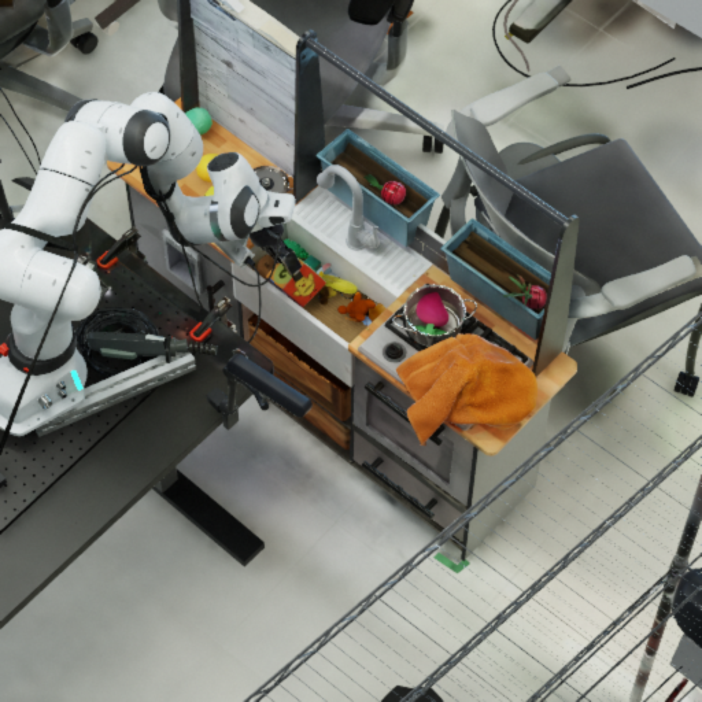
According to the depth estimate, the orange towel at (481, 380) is 4.2 meters from the camera.
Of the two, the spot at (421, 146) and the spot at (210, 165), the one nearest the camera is the spot at (210, 165).
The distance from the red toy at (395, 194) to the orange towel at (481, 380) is 0.5 meters.
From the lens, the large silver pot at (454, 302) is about 4.3 meters away.
